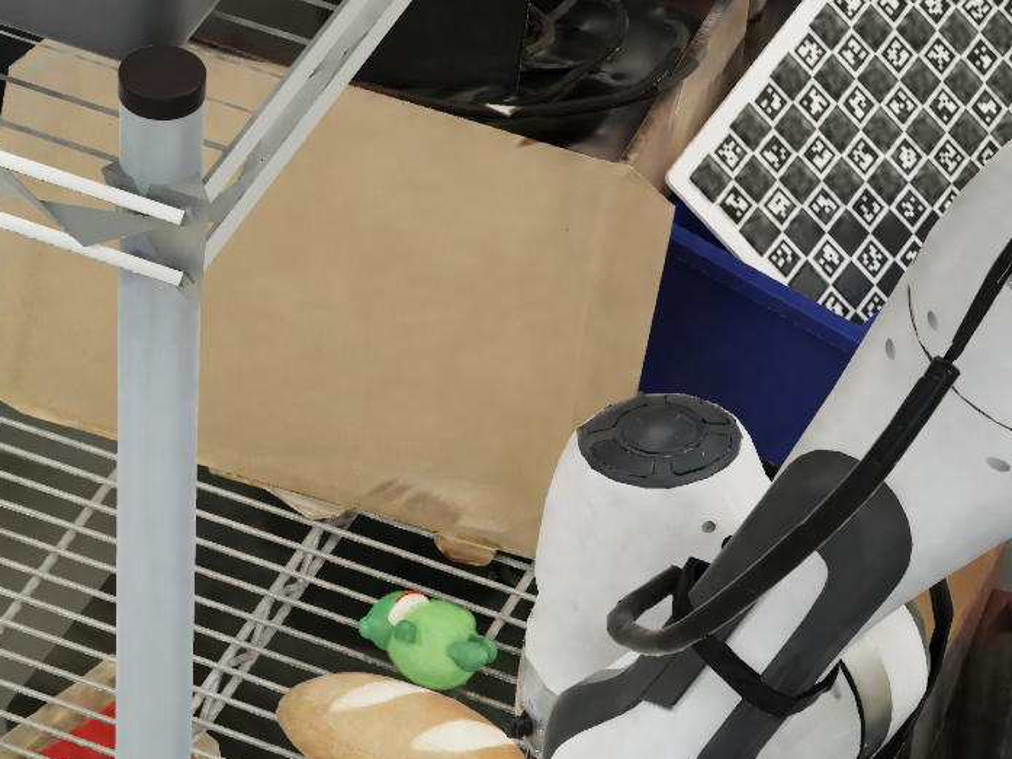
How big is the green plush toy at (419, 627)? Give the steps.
Physical size ≈ 6.2 cm
Opposite edges: (386, 595), (470, 676)
Size in pixels = √((470 - 386)² + (676 - 595)²) = 117 px
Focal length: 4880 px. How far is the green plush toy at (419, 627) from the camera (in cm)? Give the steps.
Depth = focal length · physical size / size in pixels = 4880 · 6.2 / 117 = 258.6 cm
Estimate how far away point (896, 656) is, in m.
2.030
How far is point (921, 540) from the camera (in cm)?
185.5
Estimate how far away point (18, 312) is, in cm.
262.2
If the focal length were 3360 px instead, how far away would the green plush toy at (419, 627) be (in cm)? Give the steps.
Depth = focal length · physical size / size in pixels = 3360 · 6.2 / 117 = 178.1 cm
